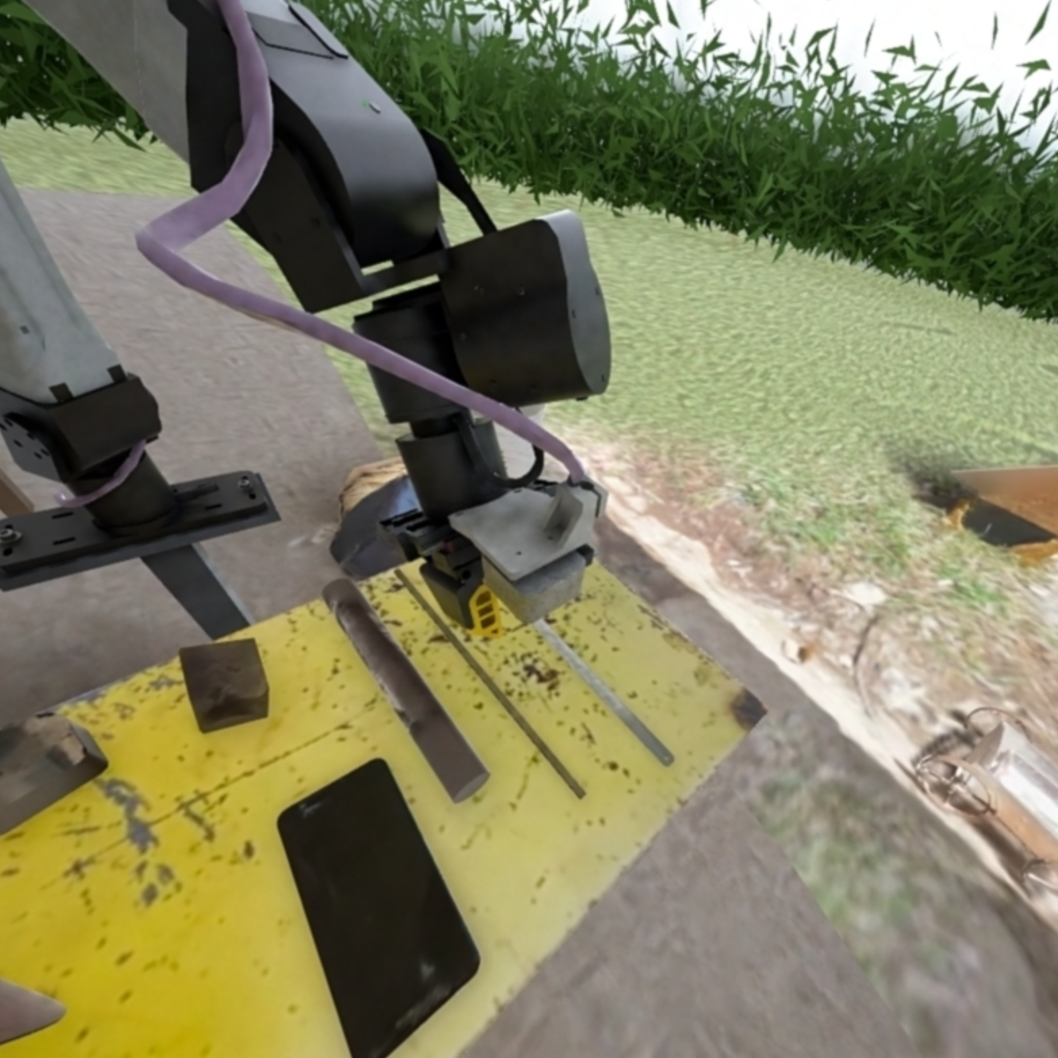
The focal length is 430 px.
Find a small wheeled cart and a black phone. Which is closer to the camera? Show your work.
Small wheeled cart: at (1055, 816), depth ≈ 117.0 cm
Black phone: at (360, 907), depth ≈ 25.5 cm
Comparison: 25.5 < 117.0
Closer: black phone
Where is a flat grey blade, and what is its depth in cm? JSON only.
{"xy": [644, 739], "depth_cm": 36.0}
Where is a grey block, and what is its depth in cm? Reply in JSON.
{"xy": [43, 773], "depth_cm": 26.4}
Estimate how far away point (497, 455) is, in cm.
25.2
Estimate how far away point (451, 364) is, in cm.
21.6
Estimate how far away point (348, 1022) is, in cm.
22.4
